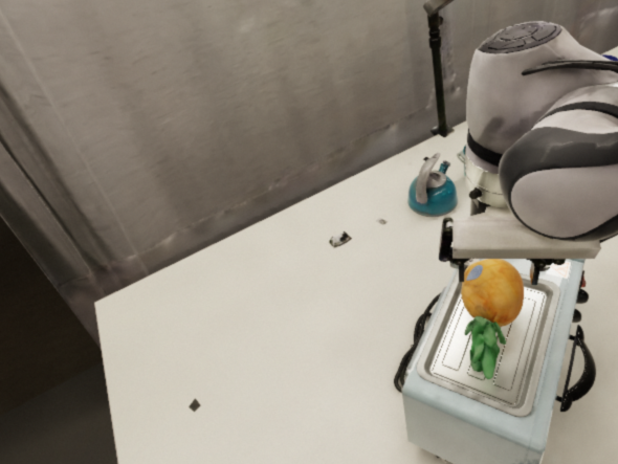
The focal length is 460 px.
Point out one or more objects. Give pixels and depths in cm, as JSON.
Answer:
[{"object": "teal kettle", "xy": [439, 204], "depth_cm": 112.1}, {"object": "orange plush pineapple", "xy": [490, 305], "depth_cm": 64.8}, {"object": "light blue breakfast station", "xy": [456, 439], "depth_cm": 66.2}]

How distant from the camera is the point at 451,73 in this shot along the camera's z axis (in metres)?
1.65

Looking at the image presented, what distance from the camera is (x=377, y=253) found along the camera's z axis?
3.604 feet

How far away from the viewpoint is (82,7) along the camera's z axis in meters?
1.04

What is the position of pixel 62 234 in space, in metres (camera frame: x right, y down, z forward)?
(-0.705, 0.005, 1.322)

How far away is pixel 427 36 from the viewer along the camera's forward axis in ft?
4.96

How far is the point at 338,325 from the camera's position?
0.98 meters

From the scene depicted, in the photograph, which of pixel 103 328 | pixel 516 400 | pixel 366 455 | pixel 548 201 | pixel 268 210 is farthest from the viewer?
pixel 268 210

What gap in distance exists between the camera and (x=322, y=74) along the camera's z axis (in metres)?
1.42

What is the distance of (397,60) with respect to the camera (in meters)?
1.51

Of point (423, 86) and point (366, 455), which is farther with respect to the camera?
point (423, 86)

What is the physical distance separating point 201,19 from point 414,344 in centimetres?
94.3

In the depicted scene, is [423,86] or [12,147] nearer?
[12,147]

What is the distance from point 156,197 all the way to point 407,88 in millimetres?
924

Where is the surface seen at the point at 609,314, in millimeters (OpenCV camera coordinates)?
(561, 154, 877)

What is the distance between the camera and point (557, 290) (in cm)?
70.1

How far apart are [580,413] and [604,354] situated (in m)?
0.12

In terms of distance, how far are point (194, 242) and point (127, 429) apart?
2.397 feet
